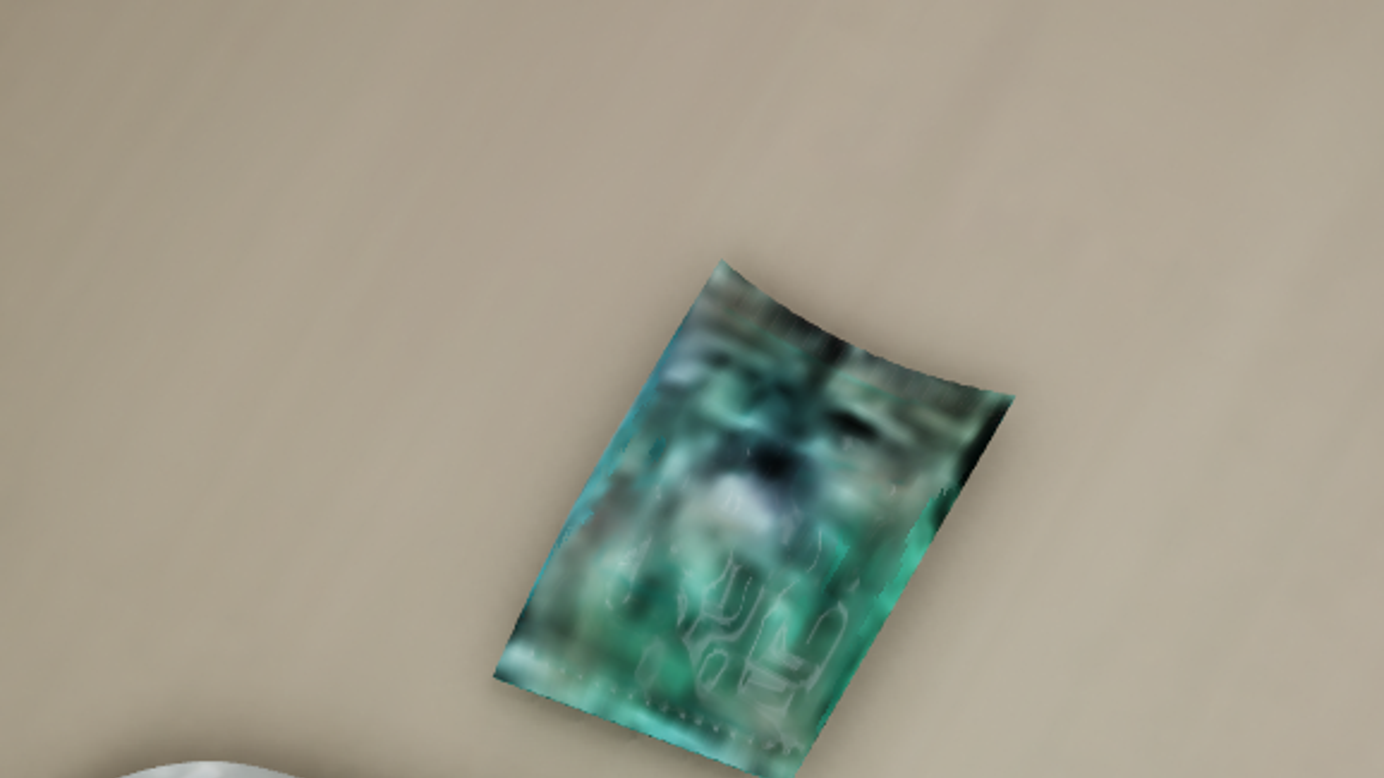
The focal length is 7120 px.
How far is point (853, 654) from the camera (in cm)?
77.6
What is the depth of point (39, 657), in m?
0.78
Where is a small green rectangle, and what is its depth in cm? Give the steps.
Position in the image: (676, 551)
Edges: (634, 729), (854, 345)
Size in pixels = √((854 - 634)² + (729 - 345)²) = 443 px
Real size ≈ 5.1 cm
Distance = focal length × real size / size in pixels = 7120 × 5.1 / 443 = 82.0 cm
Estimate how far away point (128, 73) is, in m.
0.80
